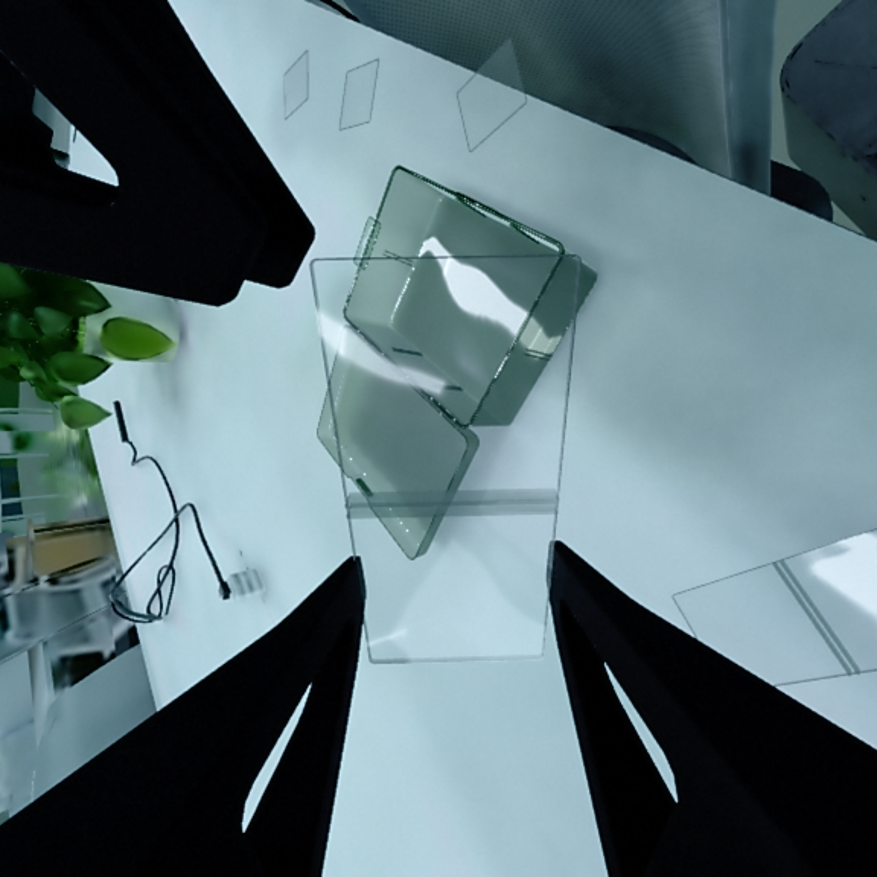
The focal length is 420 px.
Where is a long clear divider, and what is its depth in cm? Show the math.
Pixel: (463, 460)
Opposite edges: (338, 461), (563, 458)
Apparent size = √((563 - 338)² + (461 - 458)²) = 225 px
Real size ≈ 5.1 cm
Depth = focal length × real size / apparent size = 420 × 5.1 / 225 = 9.5 cm
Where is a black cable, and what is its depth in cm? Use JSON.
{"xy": [224, 597], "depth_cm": 51.9}
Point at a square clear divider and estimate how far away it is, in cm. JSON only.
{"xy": [299, 92], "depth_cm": 45.4}
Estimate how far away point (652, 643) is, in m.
0.063
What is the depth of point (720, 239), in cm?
20.8
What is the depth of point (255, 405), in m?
0.551
